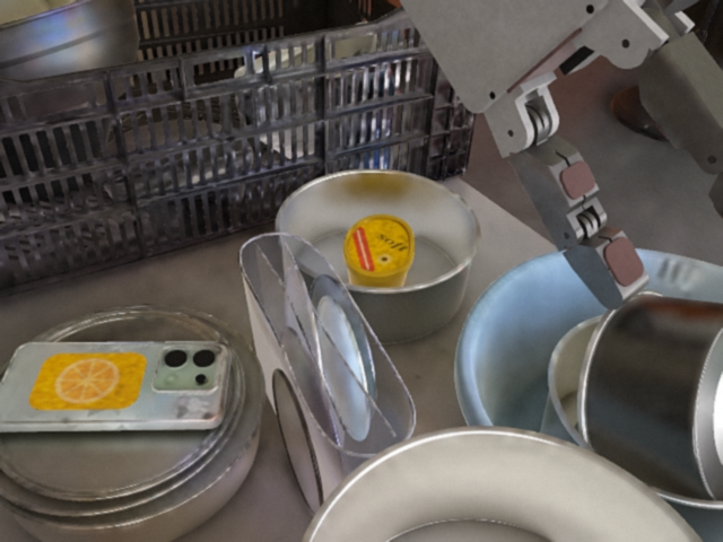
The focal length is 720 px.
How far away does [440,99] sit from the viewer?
80.2cm

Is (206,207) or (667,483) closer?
(667,483)

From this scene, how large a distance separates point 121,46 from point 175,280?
243 mm

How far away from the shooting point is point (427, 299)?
62.9cm

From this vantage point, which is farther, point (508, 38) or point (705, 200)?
point (705, 200)

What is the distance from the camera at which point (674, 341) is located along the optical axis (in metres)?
0.455

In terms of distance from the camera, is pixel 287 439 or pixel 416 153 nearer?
pixel 287 439

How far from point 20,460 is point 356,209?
1.361 feet

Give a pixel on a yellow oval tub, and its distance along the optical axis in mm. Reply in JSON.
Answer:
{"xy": [379, 241], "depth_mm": 699}

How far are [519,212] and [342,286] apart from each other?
153.6 centimetres

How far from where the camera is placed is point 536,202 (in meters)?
0.503

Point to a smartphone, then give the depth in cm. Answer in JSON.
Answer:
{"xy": [138, 398], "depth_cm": 50.9}

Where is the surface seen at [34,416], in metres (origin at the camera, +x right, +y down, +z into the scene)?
(-0.226, 0.100, 0.494)

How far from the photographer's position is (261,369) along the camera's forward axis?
562mm

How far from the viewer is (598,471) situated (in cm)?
36.2

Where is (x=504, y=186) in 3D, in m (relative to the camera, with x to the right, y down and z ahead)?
(0.419, -0.247, 2.096)

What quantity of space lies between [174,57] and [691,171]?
197.3 centimetres

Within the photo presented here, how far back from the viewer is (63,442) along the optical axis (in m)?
0.495

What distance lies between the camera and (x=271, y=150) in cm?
73.1

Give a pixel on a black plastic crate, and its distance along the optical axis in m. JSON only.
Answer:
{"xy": [435, 150], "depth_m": 0.848}
